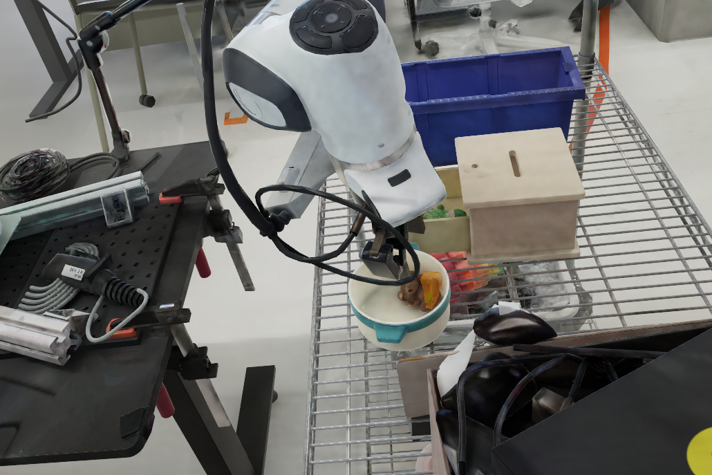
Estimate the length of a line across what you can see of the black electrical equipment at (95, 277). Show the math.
Actual size ~ 4.8 cm
Edge pixels: (91, 292), (101, 257)
Size in pixels = sqrt((101 - 91)**2 + (292 - 257)**2) = 36 px
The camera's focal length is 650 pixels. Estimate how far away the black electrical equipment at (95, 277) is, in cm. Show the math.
Distance = focal length * actual size / size in pixels = 650 * 4.8 / 36 = 86.7 cm
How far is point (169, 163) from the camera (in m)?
1.146
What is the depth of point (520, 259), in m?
0.872
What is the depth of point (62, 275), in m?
0.894
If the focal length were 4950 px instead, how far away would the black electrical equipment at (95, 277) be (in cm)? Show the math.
Distance = focal length * actual size / size in pixels = 4950 * 4.8 / 36 = 660.0 cm
